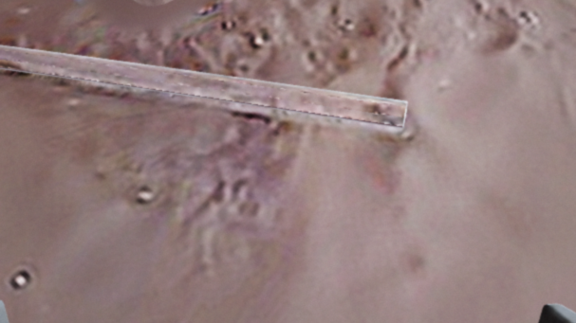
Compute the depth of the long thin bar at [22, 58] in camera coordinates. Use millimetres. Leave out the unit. 497
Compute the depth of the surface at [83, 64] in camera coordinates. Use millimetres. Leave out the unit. 484
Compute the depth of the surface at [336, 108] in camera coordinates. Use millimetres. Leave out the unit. 435
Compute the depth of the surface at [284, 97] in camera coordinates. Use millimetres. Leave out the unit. 444
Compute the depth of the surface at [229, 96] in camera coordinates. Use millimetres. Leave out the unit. 457
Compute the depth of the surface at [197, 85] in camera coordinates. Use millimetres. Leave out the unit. 460
